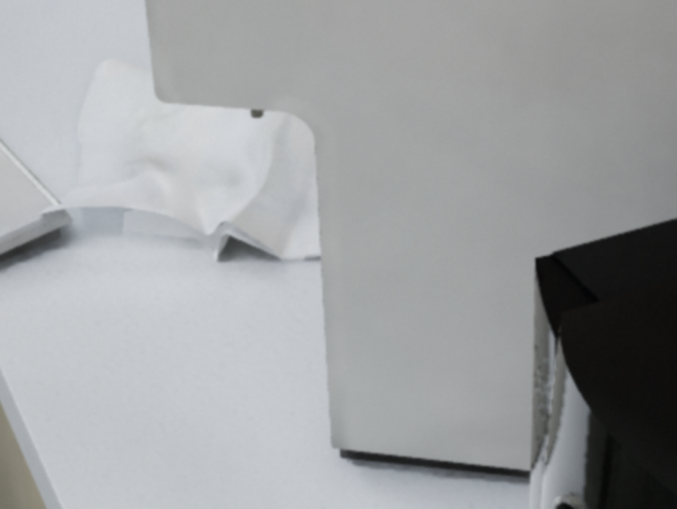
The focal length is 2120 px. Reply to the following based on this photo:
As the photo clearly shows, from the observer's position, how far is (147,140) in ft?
5.262

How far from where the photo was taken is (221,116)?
5.311ft

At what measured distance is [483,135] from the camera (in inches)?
44.94

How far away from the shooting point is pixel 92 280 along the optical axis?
4.844ft

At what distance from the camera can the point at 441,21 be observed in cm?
110.6

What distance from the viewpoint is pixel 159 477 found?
130.2cm

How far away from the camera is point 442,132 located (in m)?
1.146

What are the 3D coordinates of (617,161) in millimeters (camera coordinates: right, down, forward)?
(148, -49, 1134)

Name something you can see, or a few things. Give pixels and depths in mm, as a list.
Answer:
- light gray box (557, 46): 1101 mm

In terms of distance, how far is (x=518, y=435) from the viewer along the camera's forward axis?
1.256 metres
